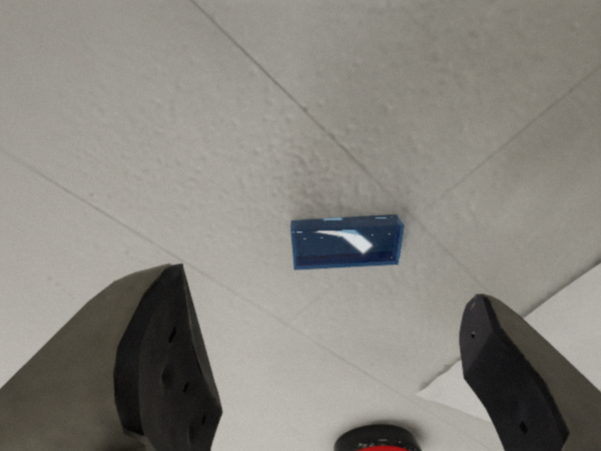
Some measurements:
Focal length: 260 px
The camera is separated from the blue stamp cap near (377, 233) by 11.2 centimetres.
For the spot at pixel (423, 386) versus the spot at pixel (311, 85), the deeper object is the spot at pixel (423, 386).
Relative to the camera, the spot at pixel (364, 103) sits at a depth of 9.8 centimetres.
Of the spot at pixel (59, 318) and the spot at pixel (445, 128), the shallower in depth is the spot at pixel (445, 128).
